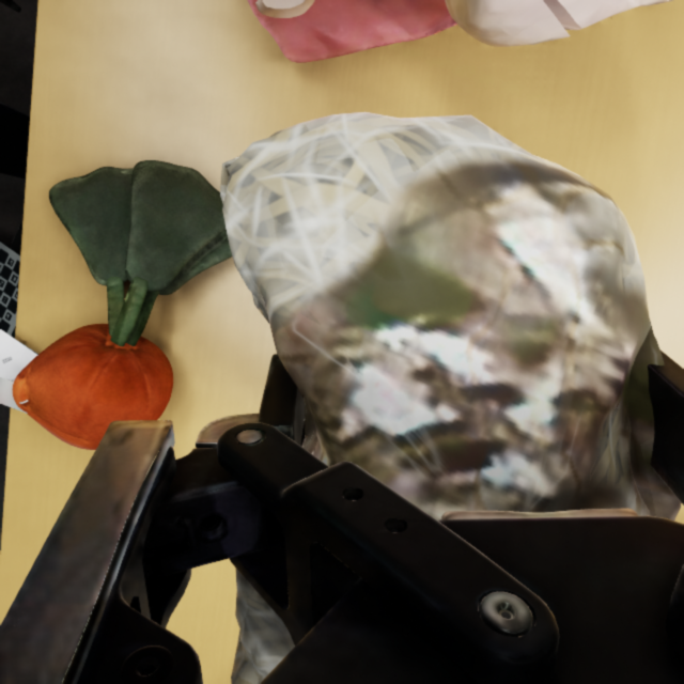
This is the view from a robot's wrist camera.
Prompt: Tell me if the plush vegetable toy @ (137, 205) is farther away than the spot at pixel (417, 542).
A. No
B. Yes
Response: B

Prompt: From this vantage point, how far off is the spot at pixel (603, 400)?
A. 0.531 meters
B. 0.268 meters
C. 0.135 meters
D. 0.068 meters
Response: C

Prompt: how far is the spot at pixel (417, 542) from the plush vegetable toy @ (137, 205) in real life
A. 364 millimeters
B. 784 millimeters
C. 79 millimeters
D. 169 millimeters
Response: A

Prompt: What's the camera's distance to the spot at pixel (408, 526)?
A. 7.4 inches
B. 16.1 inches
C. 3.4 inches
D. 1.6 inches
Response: C

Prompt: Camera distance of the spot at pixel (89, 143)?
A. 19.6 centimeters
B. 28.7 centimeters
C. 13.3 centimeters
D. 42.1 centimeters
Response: D

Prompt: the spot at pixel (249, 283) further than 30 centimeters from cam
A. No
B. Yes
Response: A

